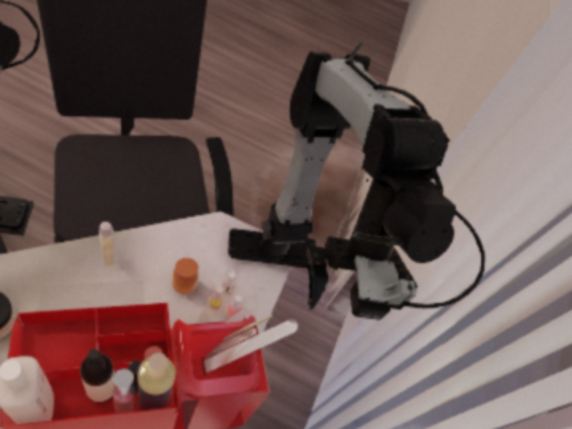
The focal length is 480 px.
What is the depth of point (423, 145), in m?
0.54
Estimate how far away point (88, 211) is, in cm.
136.7
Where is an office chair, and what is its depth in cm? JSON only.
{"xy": [128, 19], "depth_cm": 124.5}
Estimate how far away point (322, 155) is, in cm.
81.1
